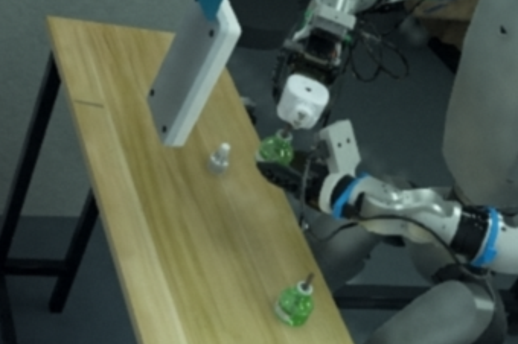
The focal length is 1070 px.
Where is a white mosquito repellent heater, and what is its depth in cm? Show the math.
Position in the image: (299, 108)
Edge pixels: (282, 96), (321, 111)
Span in the image = sqrt((321 - 282)**2 + (111 - 96)**2) = 42 px
True span ~ 5.2 cm
Depth = focal length * true span / span in the image = 1070 * 5.2 / 42 = 132.5 cm
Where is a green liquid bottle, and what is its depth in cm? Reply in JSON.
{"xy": [270, 152], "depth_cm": 137.7}
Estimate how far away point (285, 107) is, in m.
1.319
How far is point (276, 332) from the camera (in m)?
1.350
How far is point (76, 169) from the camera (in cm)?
230.7
